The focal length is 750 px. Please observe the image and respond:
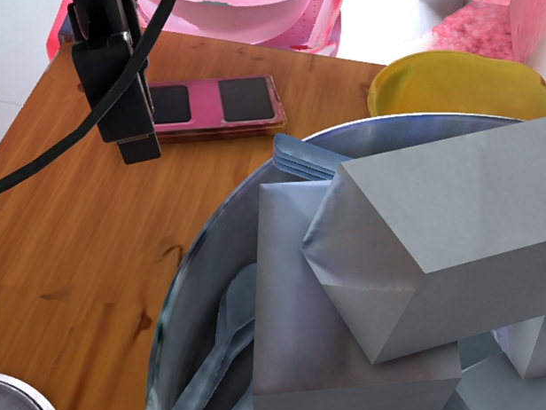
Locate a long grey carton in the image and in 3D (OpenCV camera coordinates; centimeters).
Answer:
(460, 227), at (7.4, 0.9, 29.5)

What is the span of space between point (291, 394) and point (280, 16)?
782mm

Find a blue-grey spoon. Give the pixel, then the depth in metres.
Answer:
(235, 315), 0.443 metres

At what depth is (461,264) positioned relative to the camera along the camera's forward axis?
11.17 inches

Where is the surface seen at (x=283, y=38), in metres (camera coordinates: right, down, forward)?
(0.015, -0.239, 1.060)

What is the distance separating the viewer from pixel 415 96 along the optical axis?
0.73m

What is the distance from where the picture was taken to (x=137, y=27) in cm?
39.6

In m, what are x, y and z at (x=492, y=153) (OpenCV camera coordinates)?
(0.095, -0.022, 0.321)

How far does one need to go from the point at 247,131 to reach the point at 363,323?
16.76 inches

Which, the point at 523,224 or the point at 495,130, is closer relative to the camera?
the point at 523,224

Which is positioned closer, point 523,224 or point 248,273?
point 523,224

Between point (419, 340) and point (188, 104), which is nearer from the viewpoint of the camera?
point (419, 340)

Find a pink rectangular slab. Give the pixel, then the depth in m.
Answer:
(226,117), 0.715 m

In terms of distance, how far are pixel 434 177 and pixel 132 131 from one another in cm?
16.2

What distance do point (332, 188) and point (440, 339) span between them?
0.250ft

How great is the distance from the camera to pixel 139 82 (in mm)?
369

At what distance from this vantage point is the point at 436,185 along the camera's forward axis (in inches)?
12.16

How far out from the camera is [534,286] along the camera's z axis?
0.31 meters

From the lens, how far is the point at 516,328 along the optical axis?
36.0 centimetres

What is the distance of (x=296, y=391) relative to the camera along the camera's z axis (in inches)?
11.74
